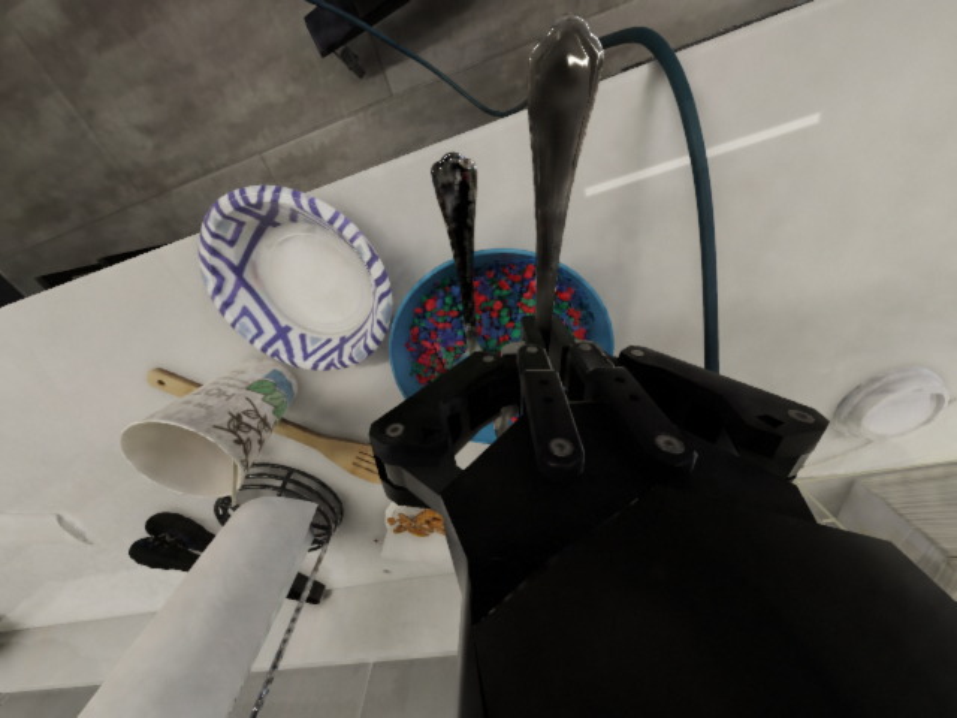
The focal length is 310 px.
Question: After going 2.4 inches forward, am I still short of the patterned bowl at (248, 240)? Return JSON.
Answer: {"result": true}

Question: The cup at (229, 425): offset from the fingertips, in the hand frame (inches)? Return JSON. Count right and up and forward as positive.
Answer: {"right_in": -9.1, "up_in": -3.8, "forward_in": 1.3}

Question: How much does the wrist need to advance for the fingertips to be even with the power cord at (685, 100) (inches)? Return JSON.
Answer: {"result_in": 3.4}

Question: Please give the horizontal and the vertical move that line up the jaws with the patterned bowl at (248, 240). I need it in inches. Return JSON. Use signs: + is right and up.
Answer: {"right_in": -8.6, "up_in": 1.2}

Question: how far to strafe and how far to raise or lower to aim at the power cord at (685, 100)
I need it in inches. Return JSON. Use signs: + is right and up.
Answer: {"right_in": 3.7, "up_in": 4.5}

